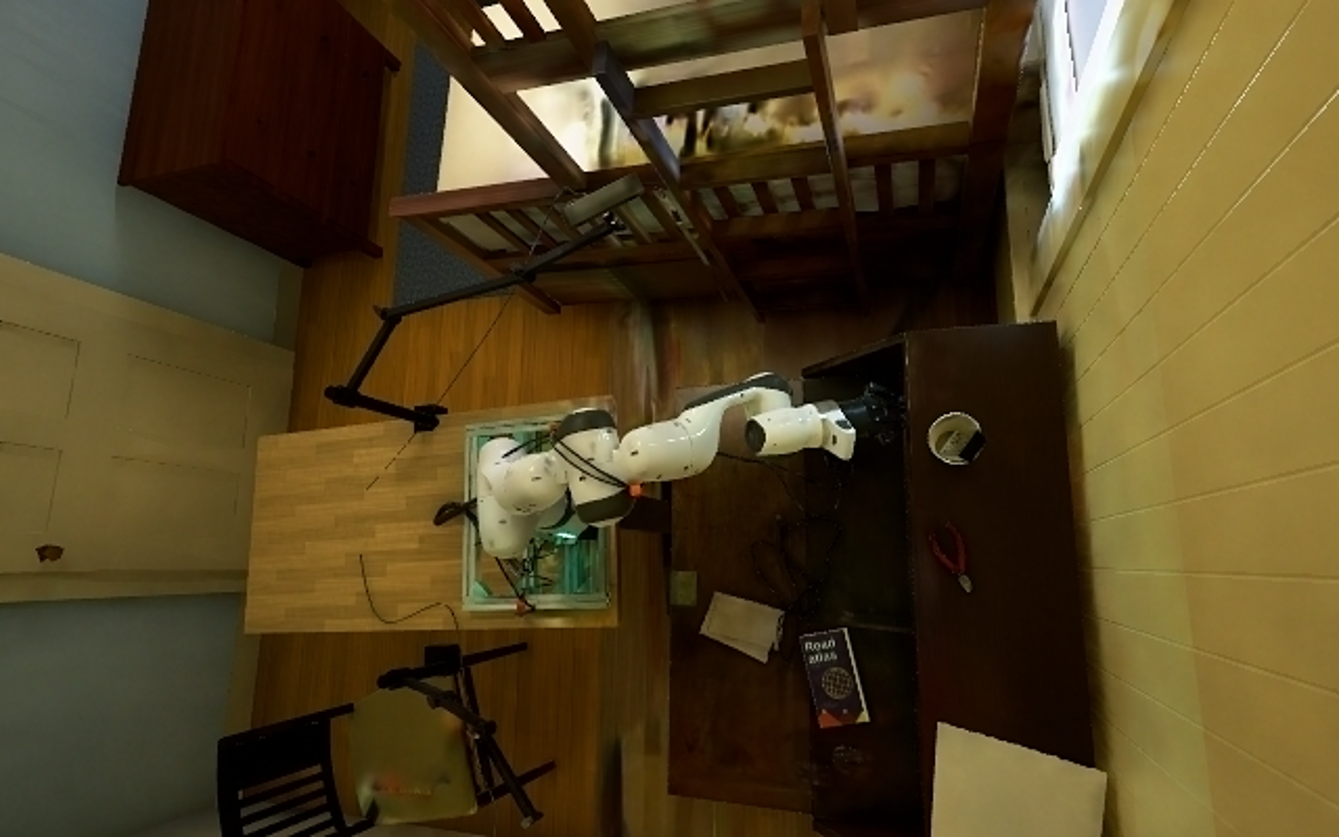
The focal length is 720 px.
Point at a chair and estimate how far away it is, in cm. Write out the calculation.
Location: (419, 758)
Edge pixels: (346, 705), (368, 828)
Size in the image = sqrt((368 - 346)^2 + (828 - 705)^2) = 125 px
Physical size ≈ 37.3 cm
Distance = focal length * physical size / size in the image = 720 * 37.3 / 125 = 214.8 cm
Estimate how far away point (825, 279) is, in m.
2.520
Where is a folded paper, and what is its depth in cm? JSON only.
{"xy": [722, 618], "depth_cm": 168.4}
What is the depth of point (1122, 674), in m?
1.107
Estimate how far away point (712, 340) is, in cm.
269.6
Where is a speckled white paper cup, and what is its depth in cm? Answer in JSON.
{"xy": [942, 432], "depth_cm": 134.4}
